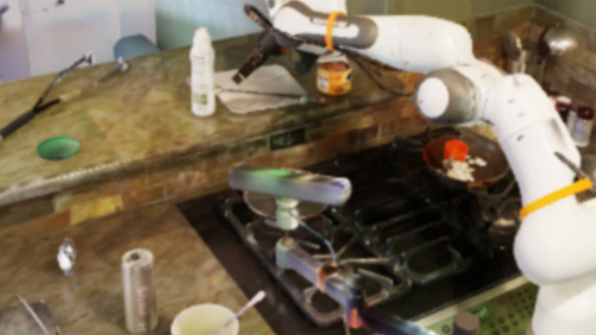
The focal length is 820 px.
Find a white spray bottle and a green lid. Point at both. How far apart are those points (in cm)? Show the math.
White spray bottle: at (205, 107), depth ≈ 185.1 cm
Green lid: at (61, 148), depth ≈ 171.3 cm
Difference across the image ≈ 28.9 cm
Depth difference = 185.1 - 171.3 = 13.8 cm
Straight-line distance = √(difference across the image² + depth difference²) = √(28.9² + 13.8²) = 32.0 cm
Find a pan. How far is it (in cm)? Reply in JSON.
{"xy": [498, 159], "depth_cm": 193.9}
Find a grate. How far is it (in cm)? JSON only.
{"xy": [473, 234], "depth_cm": 173.9}
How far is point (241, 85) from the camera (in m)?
1.993
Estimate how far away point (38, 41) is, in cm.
322.2
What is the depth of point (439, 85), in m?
1.410
